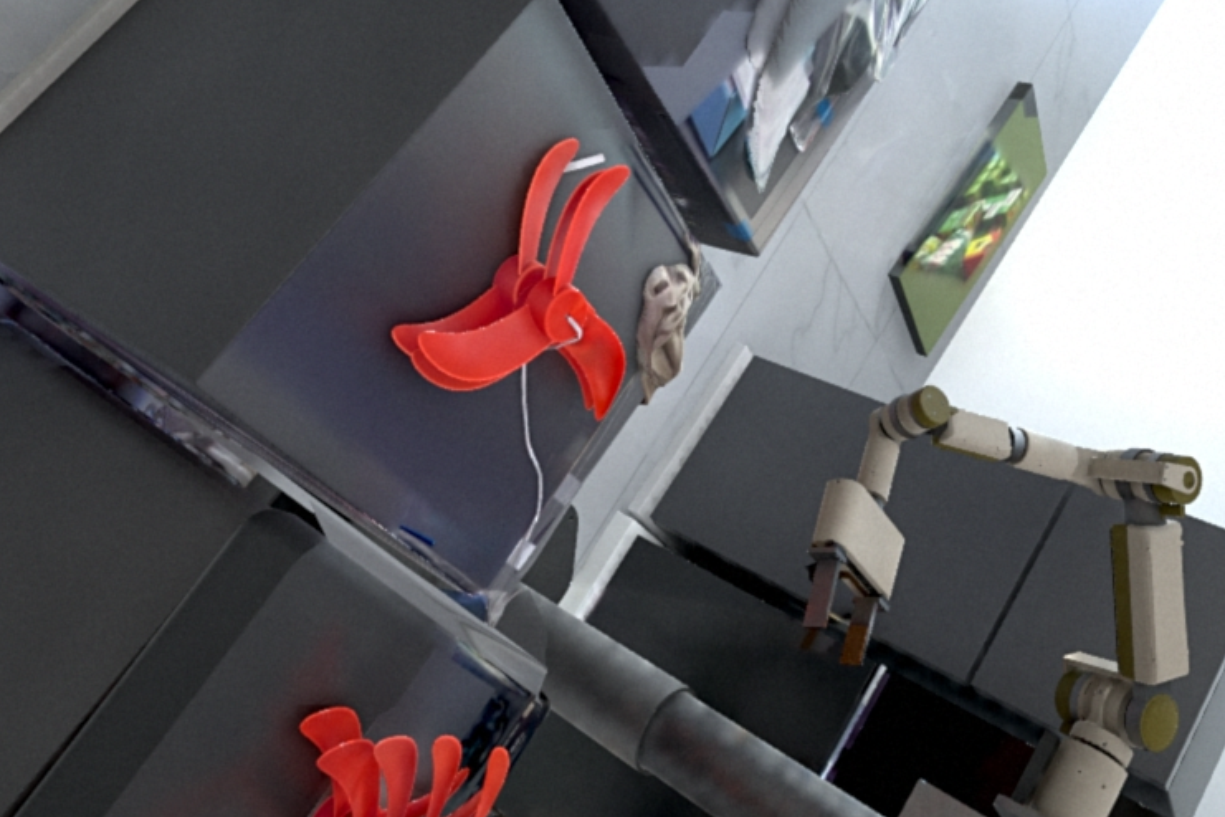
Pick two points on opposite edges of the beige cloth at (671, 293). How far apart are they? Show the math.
True size ≈ 25.8 cm
Endpoints: (645, 405), (686, 233)
Apparent size = √((686 - 645)² + (405 - 233)²) = 177 px
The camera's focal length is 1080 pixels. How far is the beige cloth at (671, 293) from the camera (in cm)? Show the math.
Distance from the camera = focal length × true size / apparent size = 1080 × 25.8 / 177 = 157.4 cm
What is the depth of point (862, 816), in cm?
155.7
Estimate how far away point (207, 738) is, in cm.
102.4
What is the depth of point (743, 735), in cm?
170.2
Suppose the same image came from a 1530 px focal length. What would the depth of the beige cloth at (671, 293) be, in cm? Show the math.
Distance from the camera = focal length × true size / apparent size = 1530 × 25.8 / 177 = 223.0 cm
